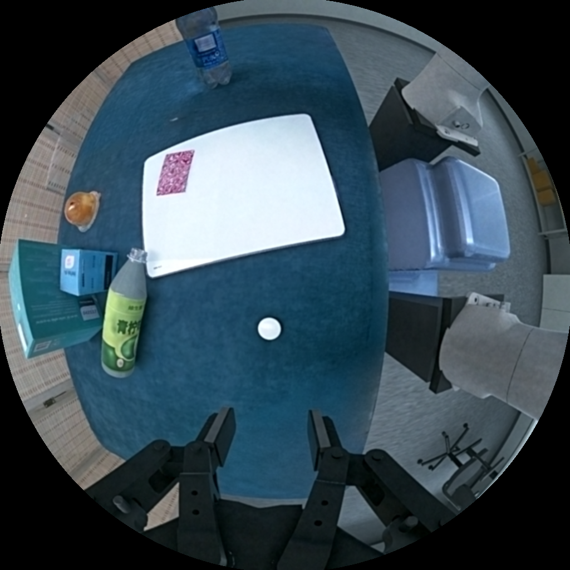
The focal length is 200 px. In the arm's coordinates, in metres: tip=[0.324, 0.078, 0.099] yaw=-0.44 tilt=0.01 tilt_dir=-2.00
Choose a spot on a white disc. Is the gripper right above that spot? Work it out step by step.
White disc: at (273, 326)
Spot straight below the gripper: (278, 347)
Offset right in the picture ≈ -0.005 m
Offset up in the picture ≈ 0.032 m
Picture right, in the arm's axes = (cos(yaw), sin(yaw)) = (cos(-0.44), sin(-0.44)) = (0.905, -0.426)
Picture up, in the arm's axes = (-sin(yaw), cos(yaw)) = (0.426, 0.905)
Move = offset right × picture right + offset up × picture up = -0.005 × (0.905, -0.426) + 0.032 × (0.426, 0.905) = (0.009, 0.031) m
New position = tip + move = (0.324, 0.078) + (0.009, 0.031) = (0.333, 0.109) m
Length of the move = √(0.009² + 0.031²) = 0.032 m
Lined up (within 0.02 m)? 0.032 ≥ 0.02, so no
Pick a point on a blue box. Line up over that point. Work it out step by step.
Blue box: at (75, 268)
Spot straight below the gripper: (278, 347)
Offset right in the picture ≈ -0.289 m
Offset up in the picture ≈ 0.111 m
Picture right, in the arm's axes = (cos(yaw), sin(yaw)) = (cos(-0.44), sin(-0.44)) = (0.905, -0.426)
Picture up, in the arm's axes = (-sin(yaw), cos(yaw)) = (0.426, 0.905)
Move = offset right × picture right + offset up × picture up = -0.289 × (0.905, -0.426) + 0.111 × (0.426, 0.905) = (-0.214, 0.224) m
New position = tip + move = (0.324, 0.078) + (-0.214, 0.224) = (0.110, 0.302) m
Length of the move = √((-0.214)² + 0.224²) = 0.310 m
Lined up before moving (within 0.02 m)? 0.310 ≥ 0.02, so no
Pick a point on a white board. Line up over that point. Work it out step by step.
White board: at (236, 190)
Spot straight below the gripper: (278, 347)
Offset right in the picture ≈ -0.057 m
Offset up in the picture ≈ 0.212 m
Picture right, in the arm's axes = (cos(yaw), sin(yaw)) = (cos(-0.44), sin(-0.44)) = (0.905, -0.426)
Picture up, in the arm's axes = (-sin(yaw), cos(yaw)) = (0.426, 0.905)
Move = offset right × picture right + offset up × picture up = -0.057 × (0.905, -0.426) + 0.212 × (0.426, 0.905) = (0.039, 0.216) m
New position = tip + move = (0.324, 0.078) + (0.039, 0.216) = (0.363, 0.294) m
Length of the move = √(0.039² + 0.216²) = 0.219 m
Lined up before moving (within 0.02 m)? 0.219 ≥ 0.02, so no
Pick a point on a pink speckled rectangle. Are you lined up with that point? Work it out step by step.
Pink speckled rectangle: at (176, 176)
Spot straight below the gripper: (278, 347)
Offset right in the picture ≈ -0.157 m
Offset up in the picture ≈ 0.252 m
Picture right, in the arm's axes = (cos(yaw), sin(yaw)) = (cos(-0.44), sin(-0.44)) = (0.905, -0.426)
Picture up, in the arm's axes = (-sin(yaw), cos(yaw)) = (0.426, 0.905)
Move = offset right × picture right + offset up × picture up = -0.157 × (0.905, -0.426) + 0.252 × (0.426, 0.905) = (-0.035, 0.295) m
New position = tip + move = (0.324, 0.078) + (-0.035, 0.295) = (0.289, 0.373) m
Length of the move = √((-0.035)² + 0.295²) = 0.297 m
Lined up (within 0.02 m)? 0.297 ≥ 0.02, so no
